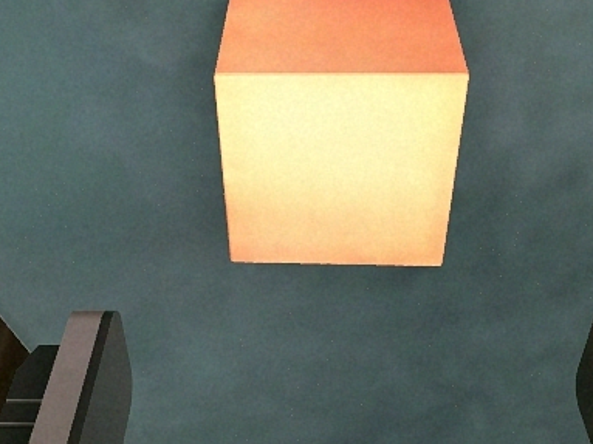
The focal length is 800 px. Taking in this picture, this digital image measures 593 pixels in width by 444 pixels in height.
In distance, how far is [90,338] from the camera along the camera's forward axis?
12.0 cm

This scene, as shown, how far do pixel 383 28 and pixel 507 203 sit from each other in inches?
3.46

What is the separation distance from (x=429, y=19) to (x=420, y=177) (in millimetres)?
35

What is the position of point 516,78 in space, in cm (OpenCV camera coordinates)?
(5.9, -3.8, 21.2)

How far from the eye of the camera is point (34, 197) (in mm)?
240

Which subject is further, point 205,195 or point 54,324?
point 54,324

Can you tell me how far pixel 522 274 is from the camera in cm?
25.7

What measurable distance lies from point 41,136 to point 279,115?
3.68 inches

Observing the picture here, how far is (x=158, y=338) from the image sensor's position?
279 millimetres

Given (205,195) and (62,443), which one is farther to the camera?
(205,195)

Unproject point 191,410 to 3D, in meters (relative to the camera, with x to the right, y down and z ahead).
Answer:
(-0.040, 0.071, 0.304)

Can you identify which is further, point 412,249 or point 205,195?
point 205,195

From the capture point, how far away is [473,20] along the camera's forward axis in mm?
202

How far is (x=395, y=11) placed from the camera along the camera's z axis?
0.179m

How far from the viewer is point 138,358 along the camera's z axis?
0.938 feet

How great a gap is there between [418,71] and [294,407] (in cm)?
17.7

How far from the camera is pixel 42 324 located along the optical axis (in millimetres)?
275

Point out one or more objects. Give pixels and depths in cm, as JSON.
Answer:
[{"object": "cube", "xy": [305, 141], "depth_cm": 16.7}]
